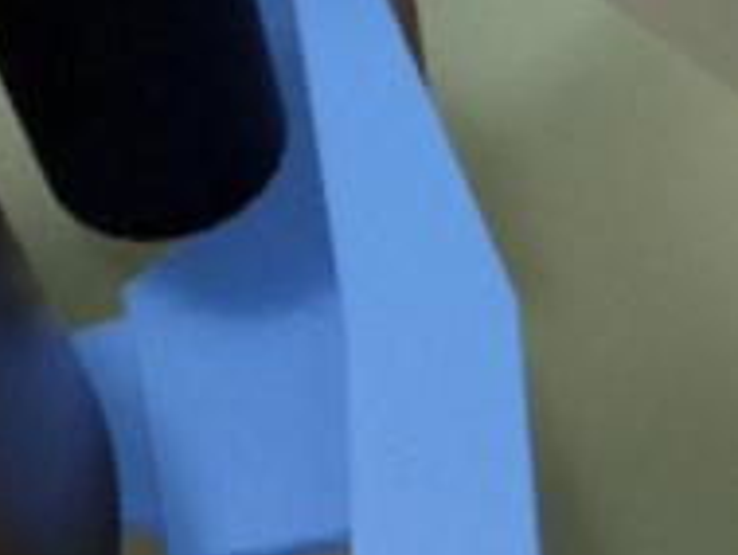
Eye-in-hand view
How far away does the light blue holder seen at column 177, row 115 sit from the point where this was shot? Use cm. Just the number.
16.1
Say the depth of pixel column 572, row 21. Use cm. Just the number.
19.2
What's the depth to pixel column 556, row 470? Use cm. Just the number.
16.3
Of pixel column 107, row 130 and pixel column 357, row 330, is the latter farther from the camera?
No
